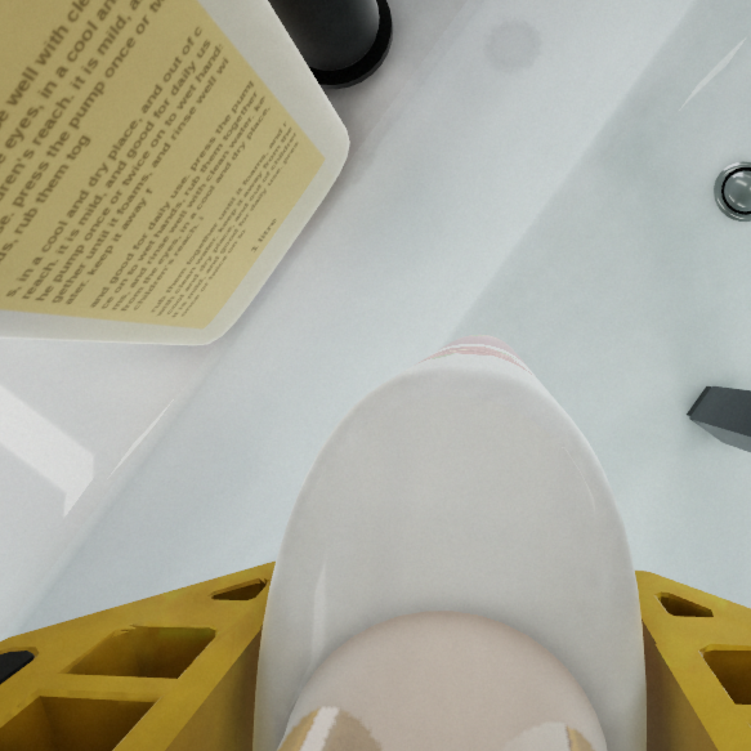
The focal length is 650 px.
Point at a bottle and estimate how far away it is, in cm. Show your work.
Location: (401, 530)
Edges: (279, 546), (641, 620)
Size in the image = √((641 − 279)² + (620 − 546)²) = 369 px
Physical size ≈ 3.5 cm
Distance from the camera = focal length × physical size / size in the image = 650 × 3.5 / 369 = 6.2 cm
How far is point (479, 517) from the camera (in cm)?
6.0
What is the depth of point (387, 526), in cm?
6.1
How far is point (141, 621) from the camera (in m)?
0.071
